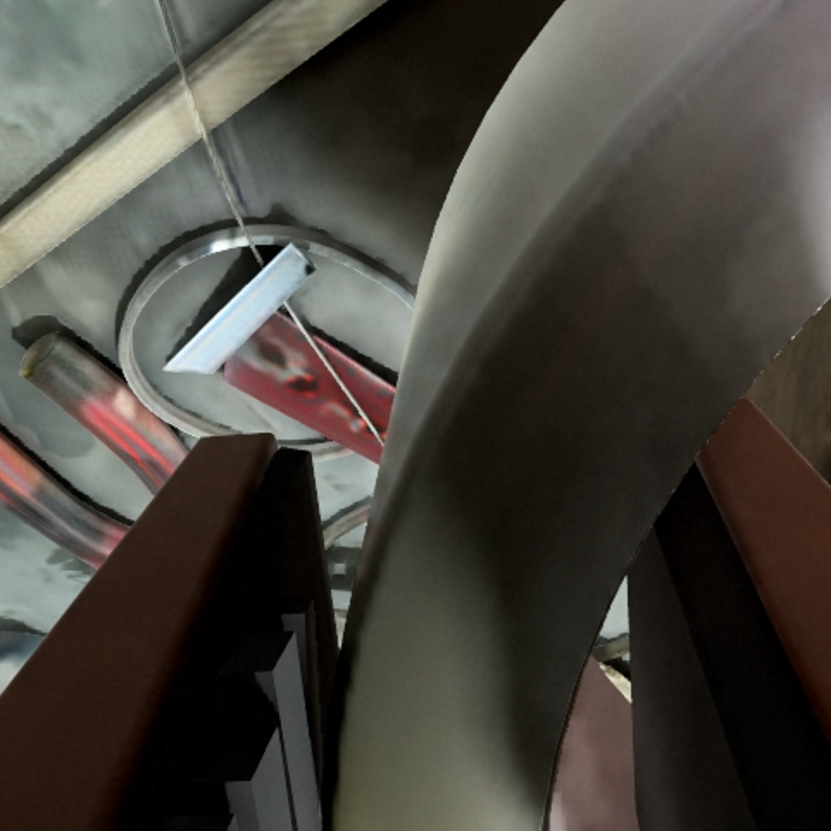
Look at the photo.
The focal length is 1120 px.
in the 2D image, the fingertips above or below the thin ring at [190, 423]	Below.
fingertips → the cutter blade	27.6 centimetres.
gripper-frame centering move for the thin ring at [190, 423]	Left by 8.7 centimetres, then down by 9.5 centimetres.
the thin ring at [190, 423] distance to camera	35.0 centimetres.
